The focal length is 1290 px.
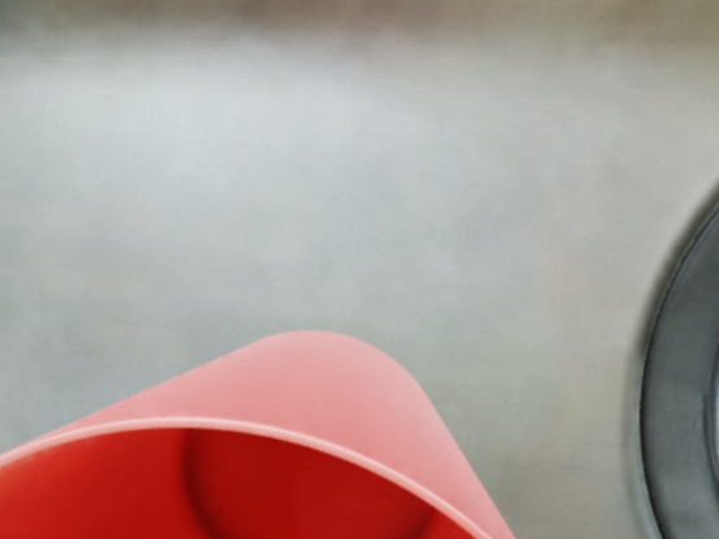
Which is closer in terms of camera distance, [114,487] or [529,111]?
[114,487]

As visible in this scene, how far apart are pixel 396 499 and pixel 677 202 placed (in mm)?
118

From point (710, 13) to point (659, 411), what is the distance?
0.352ft

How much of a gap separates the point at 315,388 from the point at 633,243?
0.643ft

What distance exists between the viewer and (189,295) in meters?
0.348

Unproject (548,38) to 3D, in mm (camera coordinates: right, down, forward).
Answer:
(48, -59, 334)

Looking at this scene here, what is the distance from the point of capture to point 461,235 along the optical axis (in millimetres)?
345

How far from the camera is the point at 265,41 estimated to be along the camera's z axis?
33.8cm

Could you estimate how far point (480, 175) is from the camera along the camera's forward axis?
0.342m

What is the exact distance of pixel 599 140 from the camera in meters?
0.339

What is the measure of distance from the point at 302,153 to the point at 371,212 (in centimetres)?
2.4

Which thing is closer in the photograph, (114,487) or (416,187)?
(114,487)

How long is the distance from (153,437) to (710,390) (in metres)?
0.185

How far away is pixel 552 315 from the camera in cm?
34.7

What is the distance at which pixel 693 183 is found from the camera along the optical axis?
341mm

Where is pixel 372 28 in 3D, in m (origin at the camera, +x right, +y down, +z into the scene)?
(0.003, -0.063, 0.336)

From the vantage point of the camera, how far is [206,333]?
349mm

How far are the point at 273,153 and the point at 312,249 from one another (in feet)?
0.091

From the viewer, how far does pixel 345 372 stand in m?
0.197

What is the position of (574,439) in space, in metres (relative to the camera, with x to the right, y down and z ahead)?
(0.058, 0.045, 0.352)
